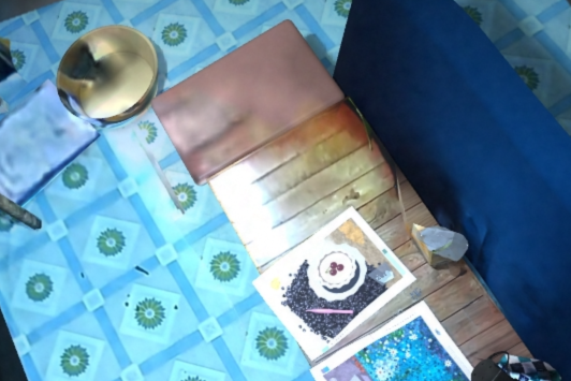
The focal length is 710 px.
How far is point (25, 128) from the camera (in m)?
2.536
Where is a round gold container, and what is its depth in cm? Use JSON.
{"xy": [91, 79], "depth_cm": 255.0}
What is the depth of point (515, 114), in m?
1.452
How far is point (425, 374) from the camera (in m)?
1.734
